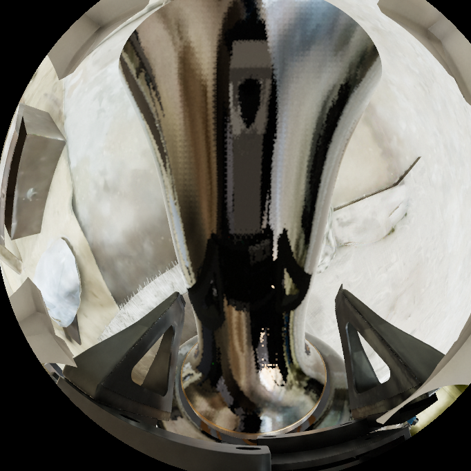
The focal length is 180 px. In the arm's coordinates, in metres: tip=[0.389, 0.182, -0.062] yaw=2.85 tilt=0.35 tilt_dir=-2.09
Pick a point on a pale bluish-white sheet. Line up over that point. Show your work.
Pale bluish-white sheet: pixel (65, 274)
Where the gripper would land: (256, 274)
Gap right in the image ≈ -0.343 m
Gap up in the image ≈ -0.069 m
Image right, in the arm's axes = (cos(yaw), sin(yaw)) = (cos(2.85), sin(2.85)) = (-0.958, 0.287)
Image up, in the arm's axes = (-sin(yaw), cos(yaw)) = (-0.287, -0.958)
Move = gap right * image right + gap up * image up = -0.343 * (-0.958, 0.287) + (-0.069) * (-0.287, -0.958) = (0.348, -0.032) m
Target = tip + move = (0.389, 0.182) + (0.348, -0.032) = (0.737, 0.150) m
Length of the move = sqrt(0.348^2 + (-0.032)^2) = 0.349 m
Already lined up (within 0.02 m)? 0.349 >= 0.02, so no
